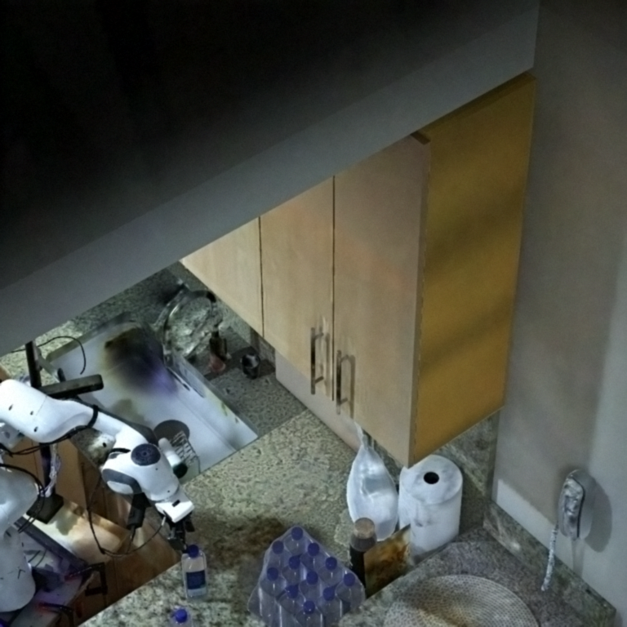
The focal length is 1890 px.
How far from the camera would you say the water bottle pack near (291,571) is? around 4.76 m
How far from the camera would you say pixel (356,439) is? around 5.23 m
How far from the camera would you say the cabinet door near (363,334) is? around 4.32 m
How far from the camera would you say the small black container near (247,362) is? around 5.48 m
How far from the camera would you say pixel (119,507) is? around 5.39 m
How far from the camera would you say pixel (264,385) is? around 5.45 m
